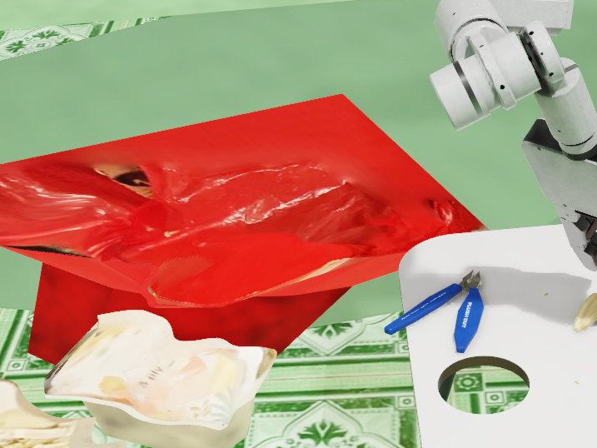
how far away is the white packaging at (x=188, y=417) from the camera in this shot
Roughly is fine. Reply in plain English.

That's 2.0 m.

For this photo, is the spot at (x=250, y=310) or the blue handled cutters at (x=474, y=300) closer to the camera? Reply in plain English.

The blue handled cutters at (x=474, y=300) is closer.

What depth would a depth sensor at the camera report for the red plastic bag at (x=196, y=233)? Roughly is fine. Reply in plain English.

Depth: 2.1 m.

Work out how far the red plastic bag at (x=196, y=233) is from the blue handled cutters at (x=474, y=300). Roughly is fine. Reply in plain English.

Just about 0.5 m.

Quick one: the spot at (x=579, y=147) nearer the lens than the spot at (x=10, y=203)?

Yes

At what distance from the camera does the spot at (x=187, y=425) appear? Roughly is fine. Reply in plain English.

Roughly 2.0 m.

